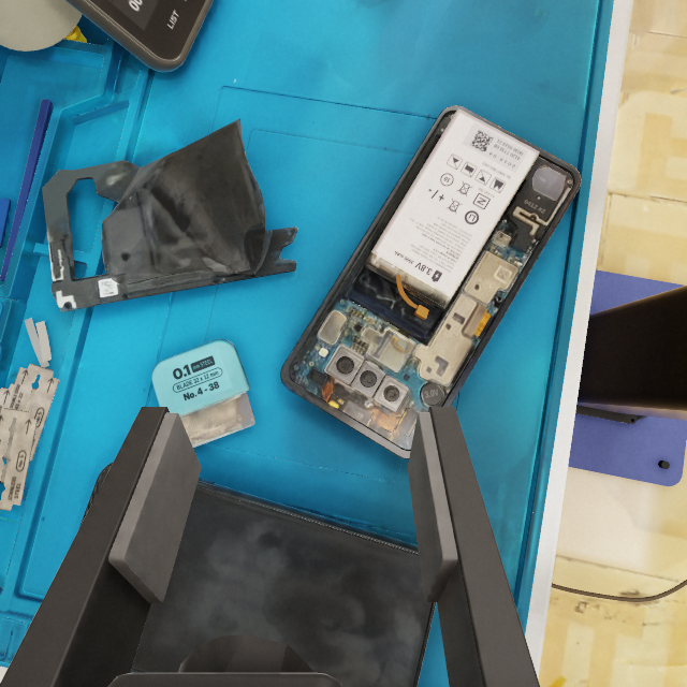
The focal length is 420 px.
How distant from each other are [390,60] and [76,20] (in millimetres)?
149

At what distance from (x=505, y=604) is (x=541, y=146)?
194 mm

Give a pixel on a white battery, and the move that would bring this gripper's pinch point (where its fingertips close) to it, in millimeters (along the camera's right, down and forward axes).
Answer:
[442,201], offset (55, -89, 65)

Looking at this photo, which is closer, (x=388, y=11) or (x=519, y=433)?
(x=519, y=433)

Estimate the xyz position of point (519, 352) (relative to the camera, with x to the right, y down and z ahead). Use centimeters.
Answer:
(7.8, 0.4, 18.4)

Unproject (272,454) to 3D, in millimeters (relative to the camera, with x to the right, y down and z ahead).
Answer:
(-32, 49, 184)

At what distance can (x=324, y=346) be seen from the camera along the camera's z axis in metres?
0.182

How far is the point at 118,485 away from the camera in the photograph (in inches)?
3.57

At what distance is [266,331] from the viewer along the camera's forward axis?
0.190 meters

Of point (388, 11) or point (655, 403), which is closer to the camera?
point (388, 11)

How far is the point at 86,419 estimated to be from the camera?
7.44 inches

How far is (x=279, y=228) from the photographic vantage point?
19.4cm

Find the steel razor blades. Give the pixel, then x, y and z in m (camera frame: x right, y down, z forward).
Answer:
(41,407), at (-0.135, 0.028, 0.185)

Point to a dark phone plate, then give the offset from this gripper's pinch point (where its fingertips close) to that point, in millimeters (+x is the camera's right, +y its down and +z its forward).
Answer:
(147, 242), offset (-77, -73, 72)

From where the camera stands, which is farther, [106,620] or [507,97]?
[507,97]

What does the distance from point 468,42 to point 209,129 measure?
13.2 centimetres

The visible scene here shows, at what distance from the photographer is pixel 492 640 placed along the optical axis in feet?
0.229

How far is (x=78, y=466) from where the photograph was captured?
0.187 metres

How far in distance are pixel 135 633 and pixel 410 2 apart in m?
0.269

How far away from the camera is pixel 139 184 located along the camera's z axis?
18.8cm

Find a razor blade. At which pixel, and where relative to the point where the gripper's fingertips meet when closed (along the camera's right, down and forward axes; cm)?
[27, 425], offset (-12.8, 0.9, 6.7)
